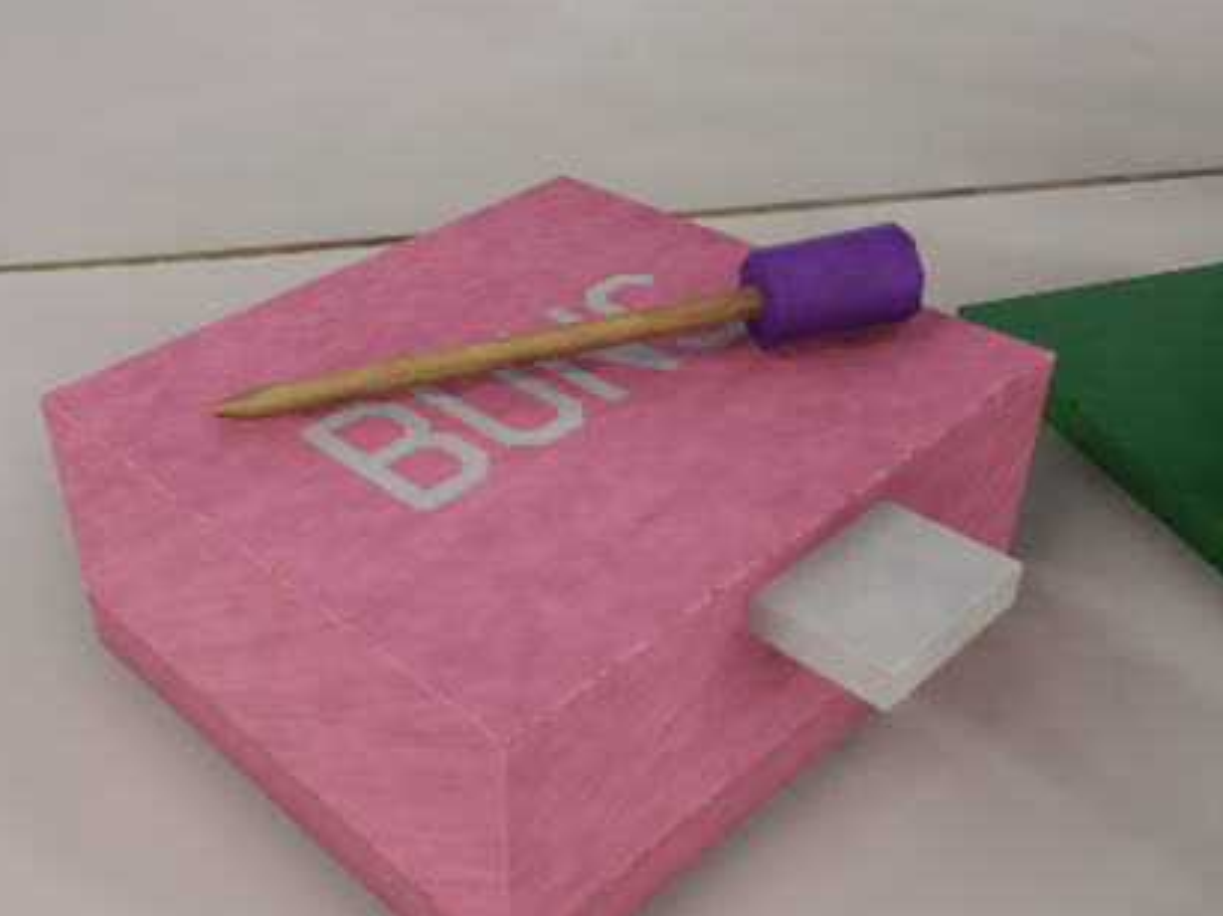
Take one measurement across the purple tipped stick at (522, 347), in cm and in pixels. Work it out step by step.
Physical size ≈ 9.5 cm
Opposite edges: (214, 409), (921, 268)
Size in pixels = √((921 − 214)² + (409 − 268)²) = 721 px
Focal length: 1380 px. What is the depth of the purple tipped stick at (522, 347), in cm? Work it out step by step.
Depth = focal length × physical size / size in pixels = 1380 × 9.5 / 721 = 18.2 cm
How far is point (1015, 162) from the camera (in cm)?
35.2
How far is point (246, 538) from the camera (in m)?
0.16
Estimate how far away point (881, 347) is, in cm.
19.0
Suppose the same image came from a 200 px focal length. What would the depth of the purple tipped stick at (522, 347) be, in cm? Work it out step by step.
Depth = focal length × physical size / size in pixels = 200 × 9.5 / 721 = 2.6 cm
